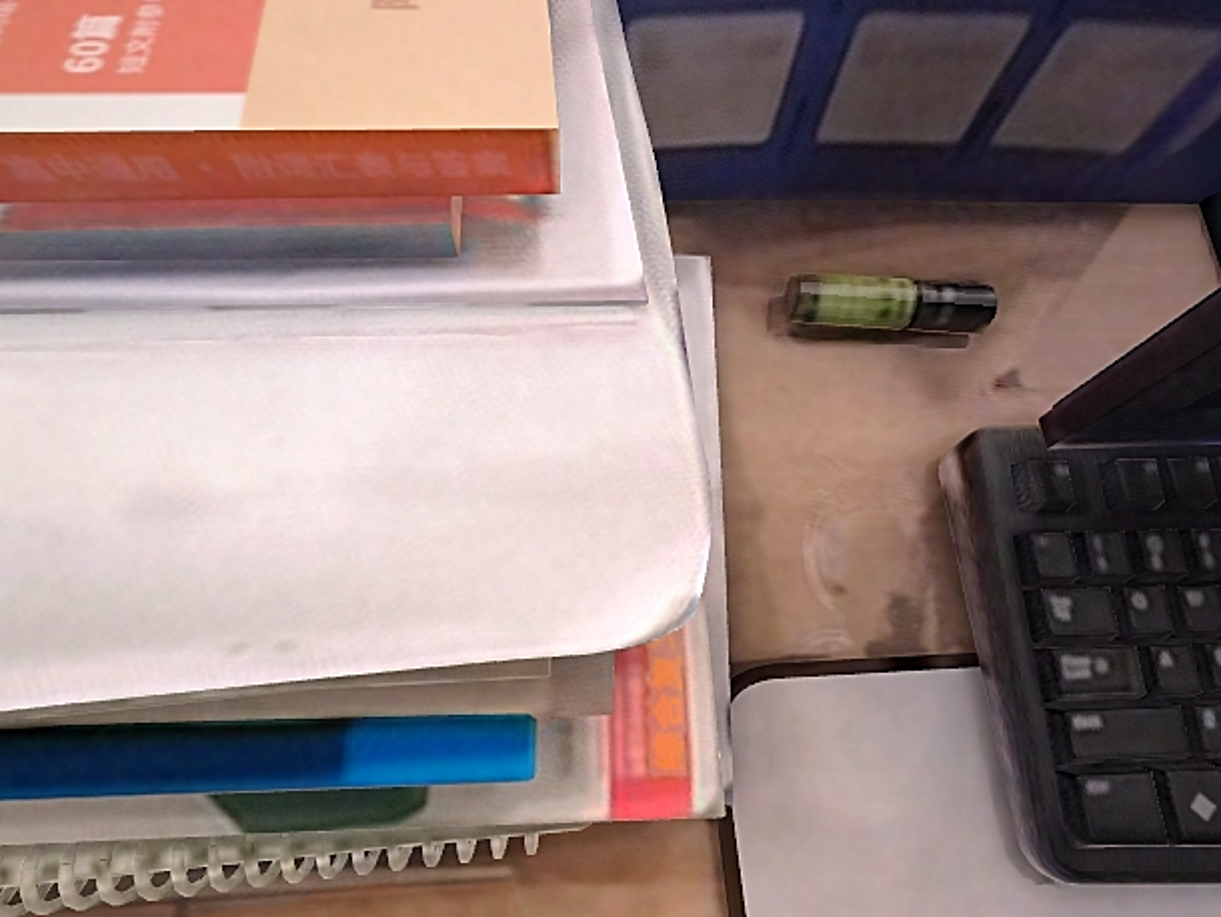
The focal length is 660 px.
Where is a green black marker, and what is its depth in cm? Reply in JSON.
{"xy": [967, 301], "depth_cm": 26.2}
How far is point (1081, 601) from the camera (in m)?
0.218
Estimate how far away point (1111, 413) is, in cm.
17.6
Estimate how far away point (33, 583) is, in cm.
11.7
